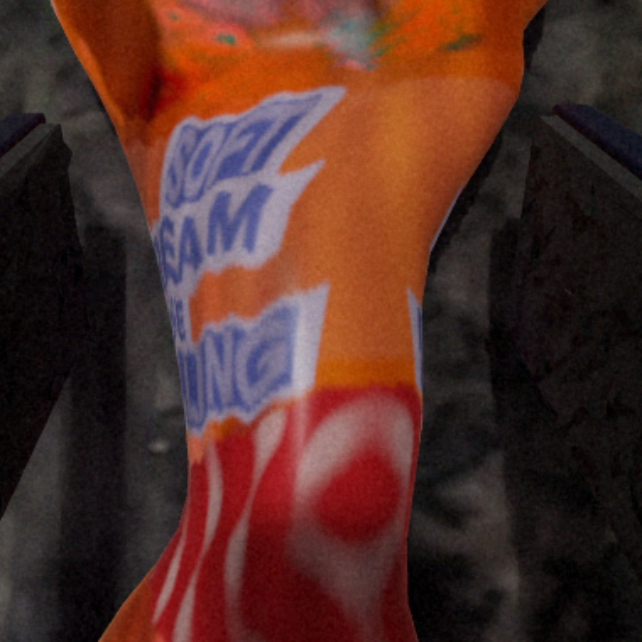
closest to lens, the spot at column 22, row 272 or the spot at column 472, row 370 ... the spot at column 22, row 272
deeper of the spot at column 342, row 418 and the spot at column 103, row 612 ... the spot at column 103, row 612
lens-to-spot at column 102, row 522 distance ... 10.0 centimetres
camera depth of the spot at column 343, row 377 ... 7.1 centimetres
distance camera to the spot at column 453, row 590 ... 9.9 centimetres
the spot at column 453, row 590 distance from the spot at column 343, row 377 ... 4.4 centimetres
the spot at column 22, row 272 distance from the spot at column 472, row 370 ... 6.1 centimetres
